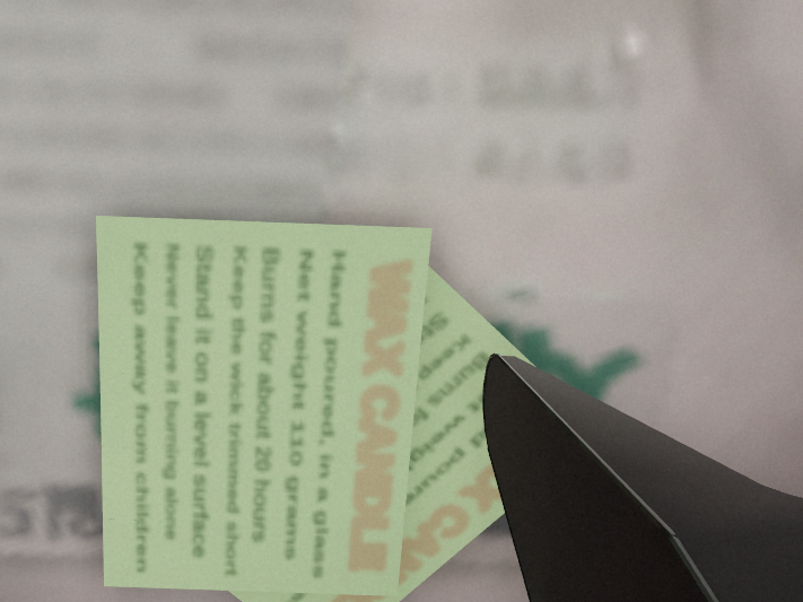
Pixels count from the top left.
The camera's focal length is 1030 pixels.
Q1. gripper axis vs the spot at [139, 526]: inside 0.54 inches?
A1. No

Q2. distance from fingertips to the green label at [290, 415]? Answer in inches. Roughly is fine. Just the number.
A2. 1

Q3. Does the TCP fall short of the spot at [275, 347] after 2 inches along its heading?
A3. No

